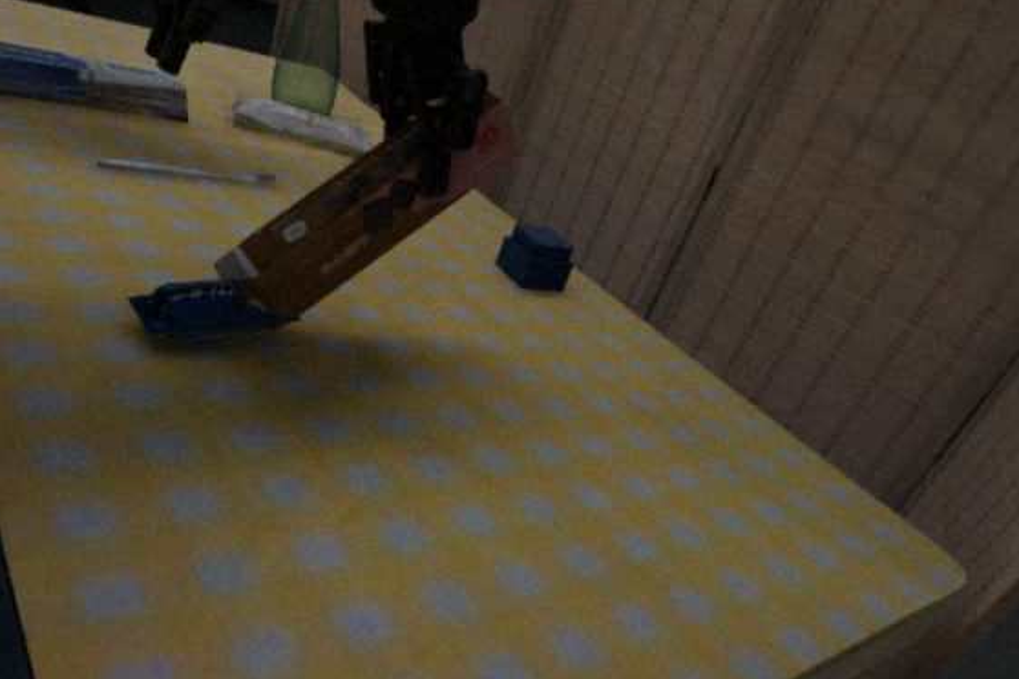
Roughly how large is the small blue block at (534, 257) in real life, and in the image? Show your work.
Actual span ≈ 8.8 cm
Opposite edges: (502, 246), (571, 270)
Span in pixels = √((571 − 502)² + (270 − 246)²) = 73 px
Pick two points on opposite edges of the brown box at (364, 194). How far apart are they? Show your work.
Actual span ≈ 7.0 cm
Opposite edges: (345, 168), (399, 242)
Span in pixels = √((399 − 345)² + (242 − 168)²) = 92 px
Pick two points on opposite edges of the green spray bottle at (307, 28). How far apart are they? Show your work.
Actual span ≈ 7.3 cm
Opposite edges: (288, 25), (339, 35)
Span in pixels = √((339 − 288)² + (35 − 25)²) = 52 px
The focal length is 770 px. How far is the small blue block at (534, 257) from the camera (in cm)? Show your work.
Depth = focal length × actual span ÷ span in pixels = 770 × 8.8 ÷ 73 = 92.8 cm
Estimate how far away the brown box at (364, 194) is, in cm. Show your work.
Depth = focal length × actual span ÷ span in pixels = 770 × 7.0 ÷ 92 = 58.6 cm
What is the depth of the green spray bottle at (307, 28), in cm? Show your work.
Depth = focal length × actual span ÷ span in pixels = 770 × 7.3 ÷ 52 = 108.1 cm
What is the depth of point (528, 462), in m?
0.601
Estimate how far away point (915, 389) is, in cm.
110.0
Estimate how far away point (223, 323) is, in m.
0.575
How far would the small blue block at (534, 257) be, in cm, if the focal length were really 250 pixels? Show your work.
Depth = focal length × actual span ÷ span in pixels = 250 × 8.8 ÷ 73 = 30.1 cm
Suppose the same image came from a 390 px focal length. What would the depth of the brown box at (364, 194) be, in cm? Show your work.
Depth = focal length × actual span ÷ span in pixels = 390 × 7.0 ÷ 92 = 29.7 cm
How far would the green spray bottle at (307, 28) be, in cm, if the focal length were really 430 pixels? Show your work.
Depth = focal length × actual span ÷ span in pixels = 430 × 7.3 ÷ 52 = 60.4 cm
